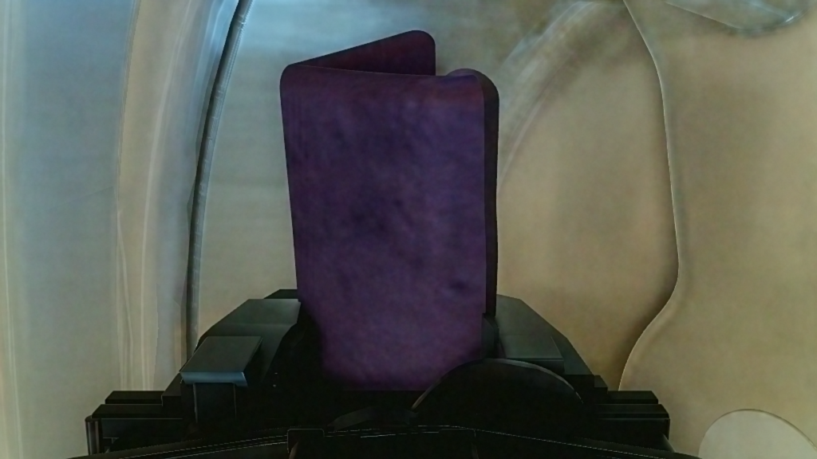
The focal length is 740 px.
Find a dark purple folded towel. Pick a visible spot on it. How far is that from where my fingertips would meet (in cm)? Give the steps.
Where the fingertips would meet: pixel (395, 336), depth ≈ 17.4 cm
Dark purple folded towel: pixel (373, 274), depth ≈ 14.4 cm
Ahead = object depth − fingertip depth = 14.4 − 17.4 = -3.0 cm
Right of the fingertips ≈ -0.4 cm
Down from the fingertips ≈ -1.6 cm
Total distance = √(ahead² + right² + down²) = √((-3.0)² + (-0.4)² + (-1.6)²) = 3.4 cm
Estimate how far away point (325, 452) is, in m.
0.104
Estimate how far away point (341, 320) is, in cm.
14.9
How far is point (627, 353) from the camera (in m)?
0.185
